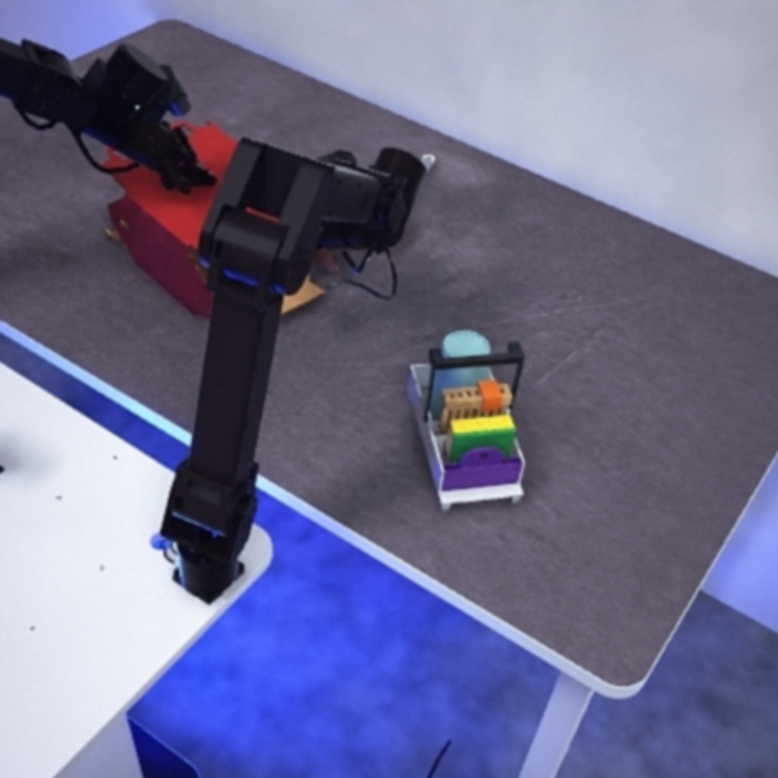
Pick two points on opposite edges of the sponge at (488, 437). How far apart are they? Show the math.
Physical size ≈ 7.9 cm
Edge pixels: (445, 442), (515, 435)
Apparent size = √((515 − 445)² + (442 − 435)²) = 70 px
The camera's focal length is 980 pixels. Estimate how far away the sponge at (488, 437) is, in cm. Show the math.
Distance = focal length × physical size / apparent size = 980 × 7.9 / 70 = 110.6 cm
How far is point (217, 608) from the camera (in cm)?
101.6
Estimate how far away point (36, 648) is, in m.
0.966
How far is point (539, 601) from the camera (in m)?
1.058
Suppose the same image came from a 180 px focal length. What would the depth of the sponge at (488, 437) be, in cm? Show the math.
Distance = focal length × physical size / apparent size = 180 × 7.9 / 70 = 20.3 cm
